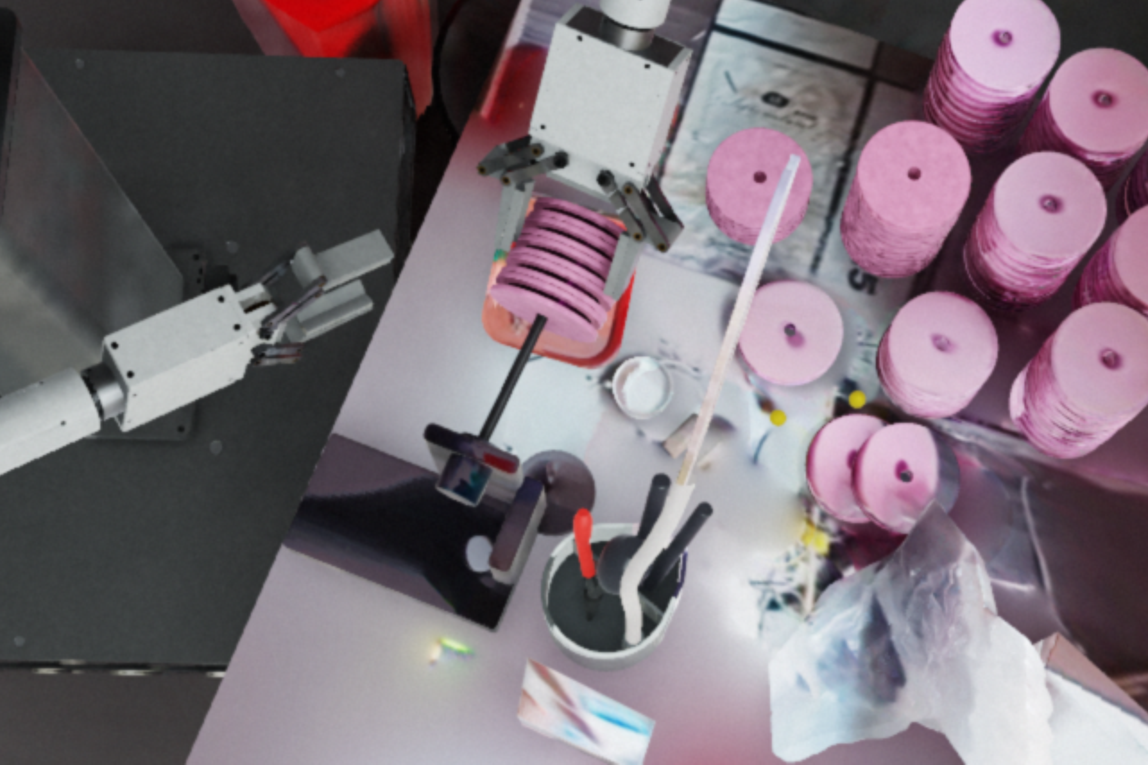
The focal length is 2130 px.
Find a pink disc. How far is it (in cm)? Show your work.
Location: (792, 309)
Edge pixels: (775, 383), (810, 283)
Size in pixels = √((810 - 775)² + (383 - 283)²) = 106 px
Real size ≈ 9.0 cm
Distance = focal length · real size / size in pixels = 2130 · 9.0 / 106 = 180.8 cm
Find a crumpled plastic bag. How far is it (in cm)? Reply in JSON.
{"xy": [971, 670], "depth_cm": 155.1}
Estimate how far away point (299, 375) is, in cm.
192.6
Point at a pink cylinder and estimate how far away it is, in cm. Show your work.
Location: (1123, 396)
Edge pixels: (1106, 302), (1106, 419)
Size in pixels = 419 - 302 = 117 px
Real size ≈ 9.0 cm
Distance = focal length · real size / size in pixels = 2130 · 9.0 / 117 = 163.8 cm
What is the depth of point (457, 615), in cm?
166.9
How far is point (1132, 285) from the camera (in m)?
1.632
